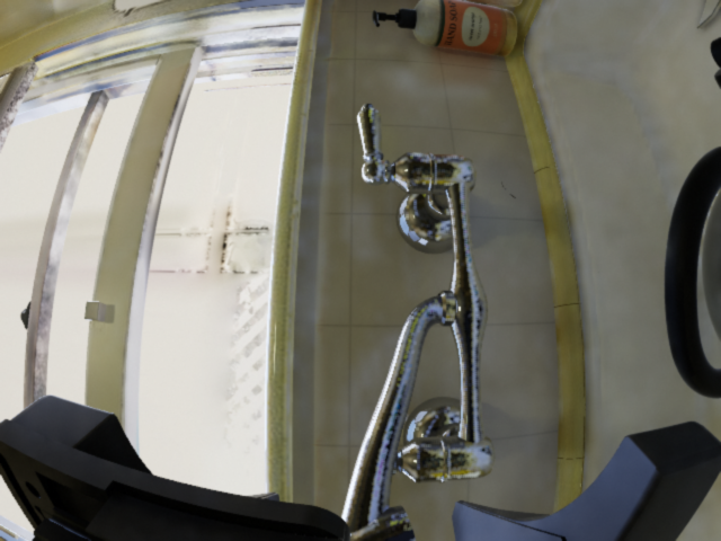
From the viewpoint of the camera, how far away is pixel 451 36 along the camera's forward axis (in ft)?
1.26

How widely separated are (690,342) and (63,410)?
219 millimetres

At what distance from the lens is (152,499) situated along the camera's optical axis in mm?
34

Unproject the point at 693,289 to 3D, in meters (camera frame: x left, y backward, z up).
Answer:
(-0.151, -0.122, -0.008)

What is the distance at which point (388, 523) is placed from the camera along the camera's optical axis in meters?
0.14

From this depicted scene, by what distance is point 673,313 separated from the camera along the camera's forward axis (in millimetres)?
129

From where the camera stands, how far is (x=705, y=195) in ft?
0.39

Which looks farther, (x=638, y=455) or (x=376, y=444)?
(x=376, y=444)

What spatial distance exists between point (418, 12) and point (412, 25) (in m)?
0.02

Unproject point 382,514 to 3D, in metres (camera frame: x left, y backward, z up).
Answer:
(-0.010, -0.144, -0.110)

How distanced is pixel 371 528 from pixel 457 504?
0.131ft

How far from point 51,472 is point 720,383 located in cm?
25.4

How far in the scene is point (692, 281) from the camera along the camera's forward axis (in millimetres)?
122

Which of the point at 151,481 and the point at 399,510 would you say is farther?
the point at 399,510

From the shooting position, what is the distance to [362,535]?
0.438 feet

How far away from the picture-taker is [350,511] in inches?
5.74

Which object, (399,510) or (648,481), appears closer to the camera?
(648,481)
